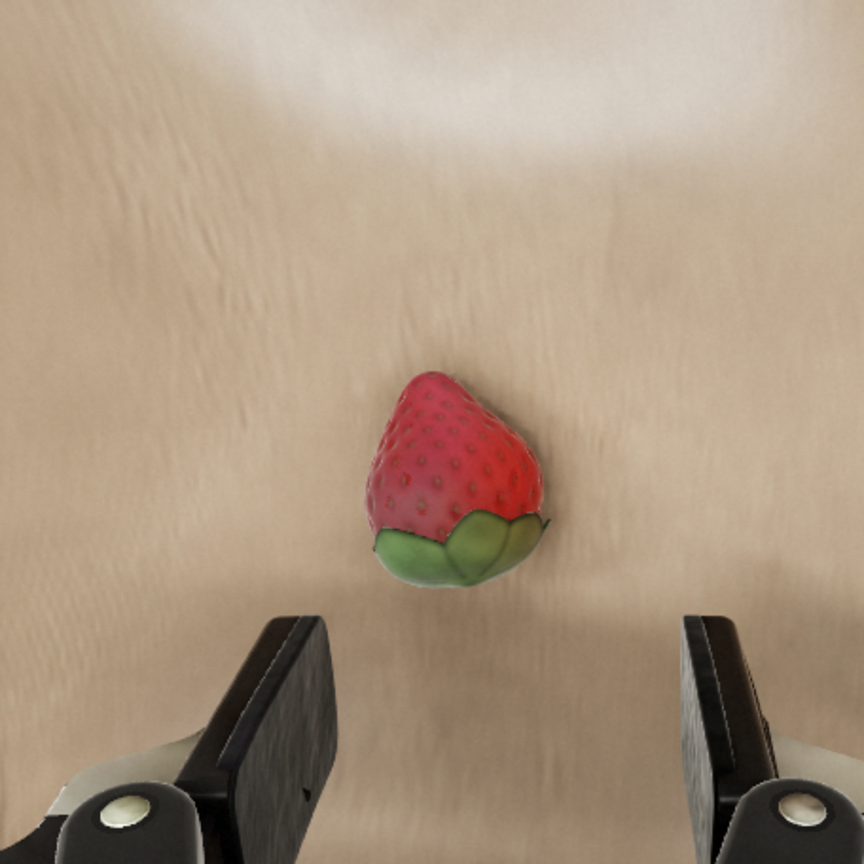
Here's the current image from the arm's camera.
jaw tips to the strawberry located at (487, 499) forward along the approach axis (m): 0.043
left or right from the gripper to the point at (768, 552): right
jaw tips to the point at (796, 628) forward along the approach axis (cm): 4.2
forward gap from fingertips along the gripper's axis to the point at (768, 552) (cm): 4.7
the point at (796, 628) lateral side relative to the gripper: right
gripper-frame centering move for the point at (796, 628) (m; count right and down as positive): [0.046, 0.017]
